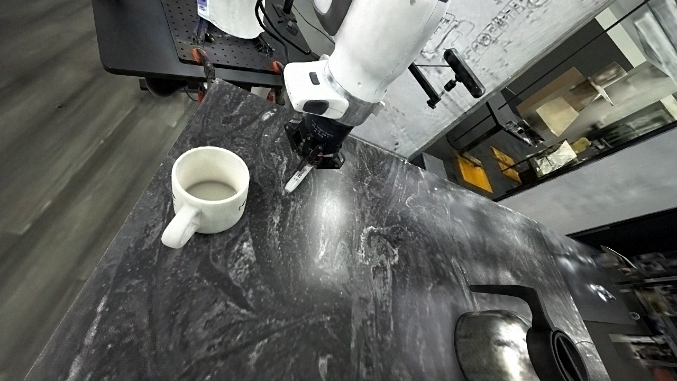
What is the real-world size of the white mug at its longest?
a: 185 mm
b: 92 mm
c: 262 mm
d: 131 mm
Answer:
d
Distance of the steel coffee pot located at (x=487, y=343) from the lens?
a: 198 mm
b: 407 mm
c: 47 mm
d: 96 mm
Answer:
b
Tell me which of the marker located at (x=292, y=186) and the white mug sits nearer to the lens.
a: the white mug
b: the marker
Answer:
a
